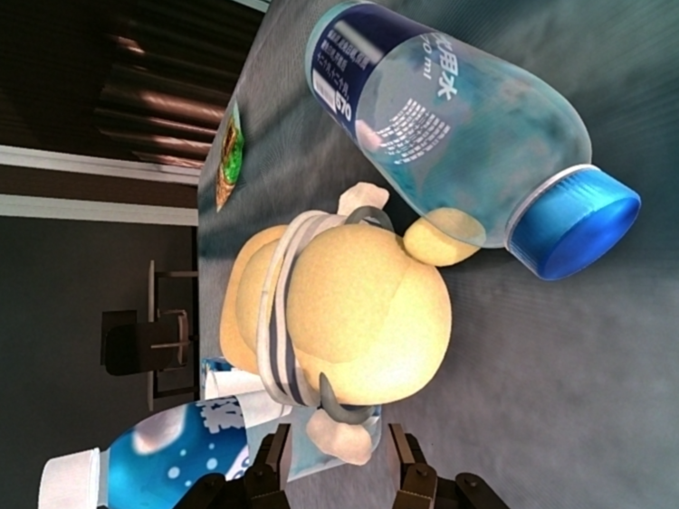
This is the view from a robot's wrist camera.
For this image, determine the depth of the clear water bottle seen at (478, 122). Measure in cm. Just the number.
11.5
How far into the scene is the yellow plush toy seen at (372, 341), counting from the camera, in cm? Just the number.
15.6
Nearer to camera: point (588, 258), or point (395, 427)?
point (588, 258)
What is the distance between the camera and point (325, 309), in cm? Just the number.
16.2
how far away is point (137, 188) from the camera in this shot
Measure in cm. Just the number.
130.6
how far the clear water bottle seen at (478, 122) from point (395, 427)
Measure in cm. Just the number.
15.2
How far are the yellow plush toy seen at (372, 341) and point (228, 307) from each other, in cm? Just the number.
11.5
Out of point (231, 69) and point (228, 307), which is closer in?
point (228, 307)
